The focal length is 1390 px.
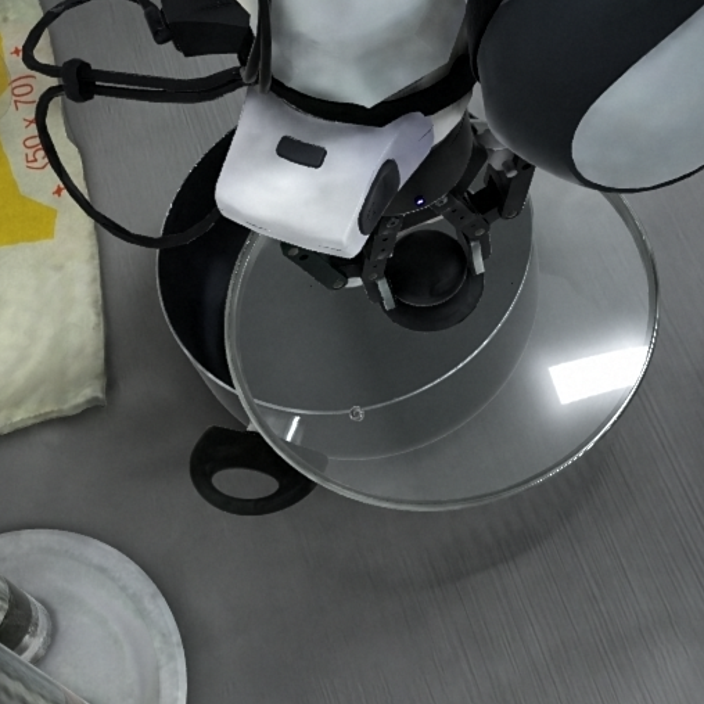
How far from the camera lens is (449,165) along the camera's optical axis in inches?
24.13

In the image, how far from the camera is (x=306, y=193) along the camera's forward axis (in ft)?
1.807

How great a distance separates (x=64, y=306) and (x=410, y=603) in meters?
0.344

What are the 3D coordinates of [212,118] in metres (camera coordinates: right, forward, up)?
(-0.108, 1.074, 0.180)

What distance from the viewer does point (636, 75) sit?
42.3 centimetres

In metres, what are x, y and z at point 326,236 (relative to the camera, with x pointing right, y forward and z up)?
(-0.010, 0.548, 0.046)

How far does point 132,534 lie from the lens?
92.6cm

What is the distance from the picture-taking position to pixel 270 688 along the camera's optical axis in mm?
861

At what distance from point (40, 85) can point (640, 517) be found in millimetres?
590

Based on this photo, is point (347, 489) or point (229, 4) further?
point (347, 489)

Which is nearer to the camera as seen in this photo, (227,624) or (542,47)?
(542,47)

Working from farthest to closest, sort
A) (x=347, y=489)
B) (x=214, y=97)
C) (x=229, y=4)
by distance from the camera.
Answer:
(x=347, y=489) → (x=229, y=4) → (x=214, y=97)

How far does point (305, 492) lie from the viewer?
31.58 inches

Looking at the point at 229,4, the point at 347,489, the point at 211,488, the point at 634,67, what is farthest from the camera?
the point at 211,488

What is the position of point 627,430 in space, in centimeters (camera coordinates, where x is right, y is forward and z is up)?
(17.7, 89.5, -5.0)

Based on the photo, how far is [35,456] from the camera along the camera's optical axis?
96.7 cm

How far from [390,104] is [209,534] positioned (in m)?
0.448

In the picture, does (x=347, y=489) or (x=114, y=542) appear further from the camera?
(x=114, y=542)

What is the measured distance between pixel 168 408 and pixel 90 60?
32.9 centimetres

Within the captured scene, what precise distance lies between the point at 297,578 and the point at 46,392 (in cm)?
23.4

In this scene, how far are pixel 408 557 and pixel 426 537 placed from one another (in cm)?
1.8

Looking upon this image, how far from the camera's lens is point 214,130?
1.068 meters

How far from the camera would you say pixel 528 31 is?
43.1 centimetres
